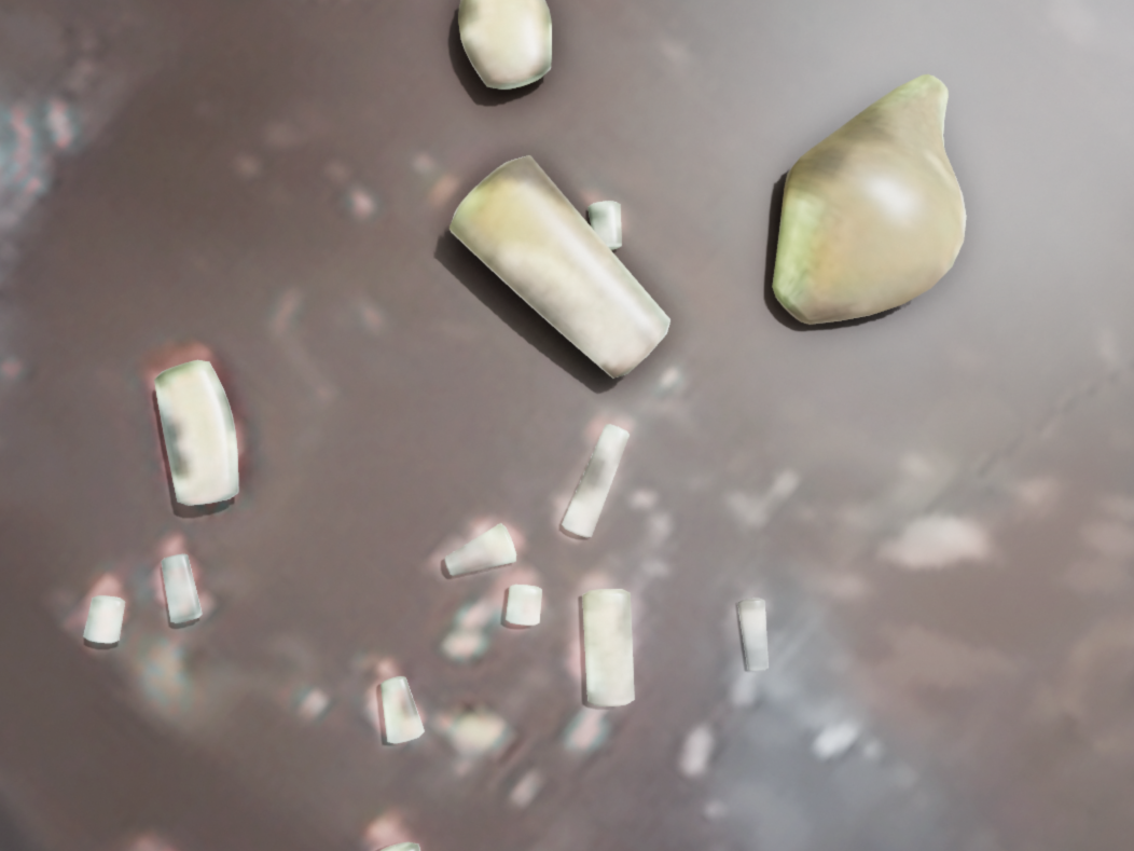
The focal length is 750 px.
### Camera distance of the food scrap located at (881, 211)?
105 millimetres.

### How wide does the hand have to open to take the food scrap located at (881, 211)?
26 millimetres.

